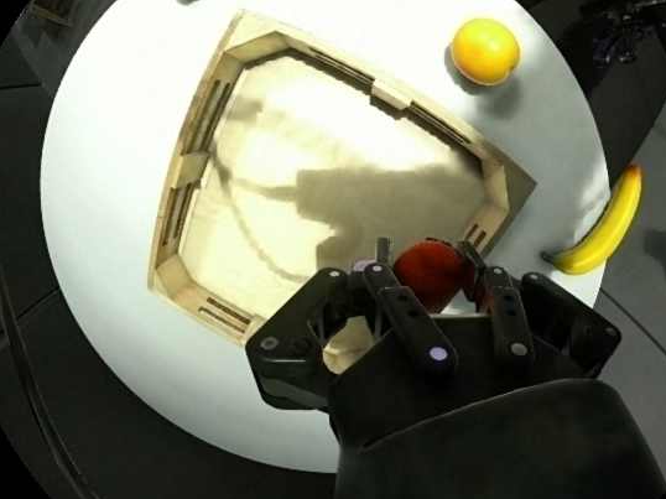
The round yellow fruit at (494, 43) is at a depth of 13.7 centimetres.
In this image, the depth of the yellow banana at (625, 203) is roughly 18.5 centimetres.
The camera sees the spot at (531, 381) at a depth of 5.9 centimetres.
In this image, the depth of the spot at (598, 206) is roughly 22.1 centimetres.
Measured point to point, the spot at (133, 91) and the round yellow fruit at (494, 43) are 37.0 centimetres apart.
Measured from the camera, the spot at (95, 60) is 21.2 centimetres away.
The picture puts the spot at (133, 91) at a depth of 23.0 centimetres.
